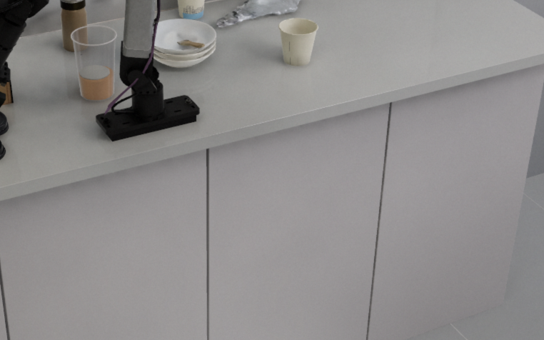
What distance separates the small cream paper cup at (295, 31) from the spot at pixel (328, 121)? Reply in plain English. The actual distance between the small cream paper cup at (295, 31) and the spot at pixel (328, 121) is close to 0.22 m.
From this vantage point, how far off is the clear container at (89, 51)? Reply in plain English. Seen from the camera, the clear container at (89, 51) lies at a depth of 2.20 m.
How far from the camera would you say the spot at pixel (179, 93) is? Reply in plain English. The z-distance from the camera to the spot at pixel (179, 93) is 2.31 m.
